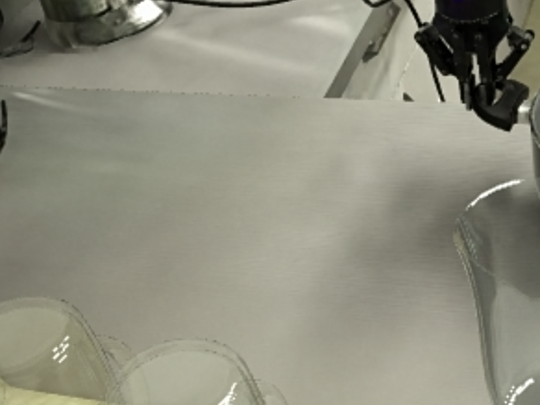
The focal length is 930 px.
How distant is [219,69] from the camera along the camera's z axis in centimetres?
139.1

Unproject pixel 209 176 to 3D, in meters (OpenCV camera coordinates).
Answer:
(-0.074, -0.032, 1.182)

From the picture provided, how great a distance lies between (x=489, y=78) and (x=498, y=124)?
51 mm

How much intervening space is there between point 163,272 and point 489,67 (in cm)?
42.3

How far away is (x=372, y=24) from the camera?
1447 mm

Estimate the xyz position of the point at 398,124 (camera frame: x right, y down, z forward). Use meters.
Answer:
(0.165, -0.100, 1.183)

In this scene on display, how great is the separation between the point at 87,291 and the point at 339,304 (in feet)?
0.95

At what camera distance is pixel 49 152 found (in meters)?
1.31

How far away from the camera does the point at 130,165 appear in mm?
1239

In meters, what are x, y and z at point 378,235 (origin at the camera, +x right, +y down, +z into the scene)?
(0.120, 0.037, 1.024)

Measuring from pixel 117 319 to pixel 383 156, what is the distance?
0.37 meters

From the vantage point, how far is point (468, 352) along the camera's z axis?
0.86 m

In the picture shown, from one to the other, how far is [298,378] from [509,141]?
418 millimetres

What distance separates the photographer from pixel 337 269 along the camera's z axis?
997 millimetres

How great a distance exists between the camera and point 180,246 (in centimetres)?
108.5

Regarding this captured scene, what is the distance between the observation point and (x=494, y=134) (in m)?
1.12

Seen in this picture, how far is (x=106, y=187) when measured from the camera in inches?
47.67
